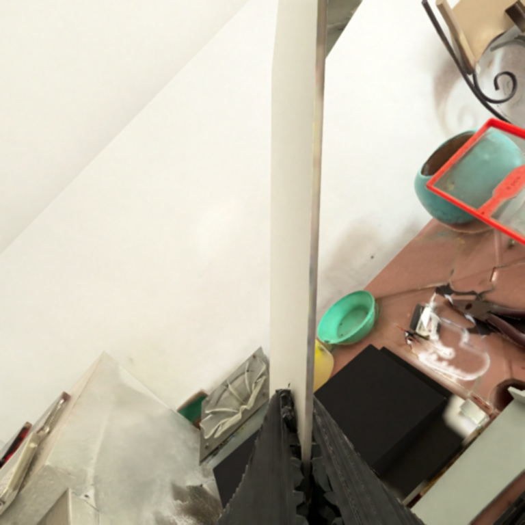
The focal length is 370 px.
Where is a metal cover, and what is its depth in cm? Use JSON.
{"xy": [291, 279], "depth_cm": 8.1}
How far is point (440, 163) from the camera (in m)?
0.68
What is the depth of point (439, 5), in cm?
64.5
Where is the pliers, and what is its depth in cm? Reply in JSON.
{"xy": [509, 333], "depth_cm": 42.9}
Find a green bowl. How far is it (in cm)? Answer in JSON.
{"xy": [352, 324], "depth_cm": 68.3}
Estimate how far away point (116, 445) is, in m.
0.54
